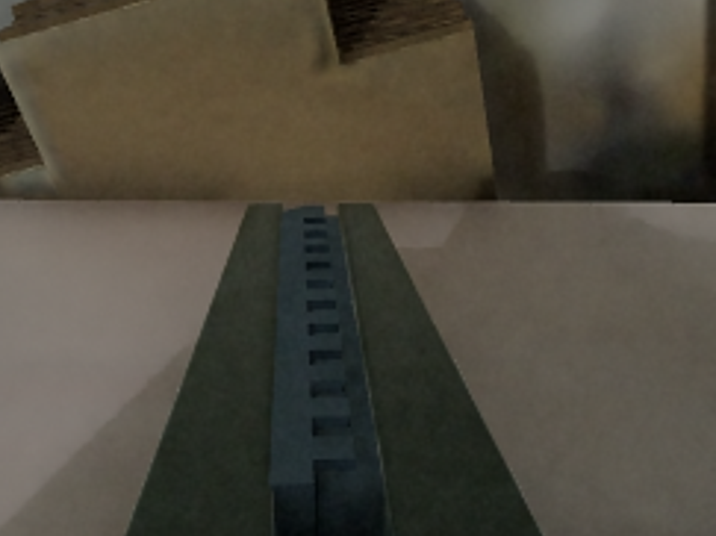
1. What's farther from the viewpoint: the spot at pixel <272, 207> or the spot at pixel <676, 33>?
The spot at pixel <676, 33>.
2. What's the distance to the spot at pixel <584, 522> from the camera position in meters?
0.09 meters.
3. Pick the nearer of the spot at pixel <617, 260> and the spot at pixel <705, 428>.
The spot at pixel <705, 428>.
4. Estimate the true distance between the spot at pixel <272, 207> and the spot at pixel <676, 33>. Measure in meters.
0.15 meters.
5. Under 0.14 meters from the camera, the spot at pixel <325, 234>?
Yes.
6. If I drew a straight line from the spot at pixel <705, 428> to the spot at pixel <611, 54>, how long would it be in meters?
0.12 meters.
